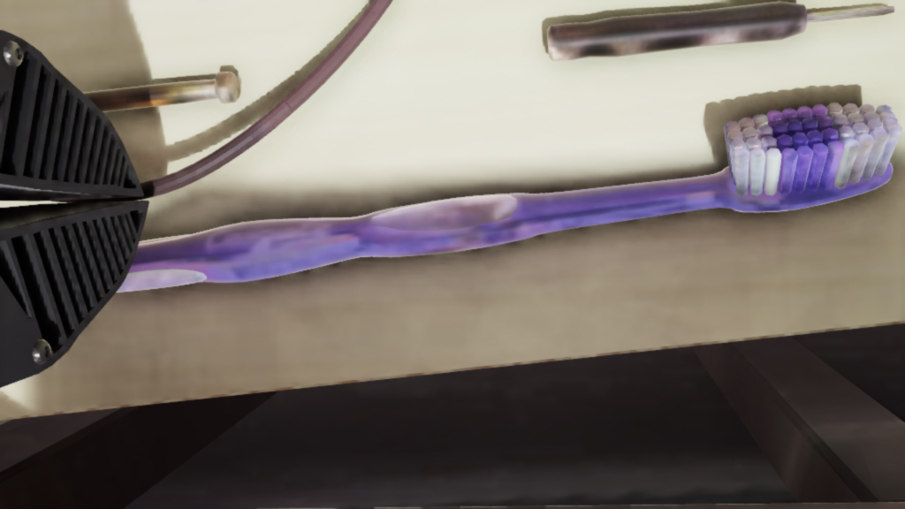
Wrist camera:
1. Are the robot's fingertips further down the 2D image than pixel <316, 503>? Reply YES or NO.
NO.
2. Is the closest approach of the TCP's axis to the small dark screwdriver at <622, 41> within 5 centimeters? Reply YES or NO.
NO
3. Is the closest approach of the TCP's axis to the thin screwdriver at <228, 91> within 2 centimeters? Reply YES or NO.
NO
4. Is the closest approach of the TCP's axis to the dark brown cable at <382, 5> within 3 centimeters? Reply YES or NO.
NO
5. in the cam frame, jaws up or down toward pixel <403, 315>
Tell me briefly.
I'd say down.
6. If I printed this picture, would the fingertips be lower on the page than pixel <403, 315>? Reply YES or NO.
NO.
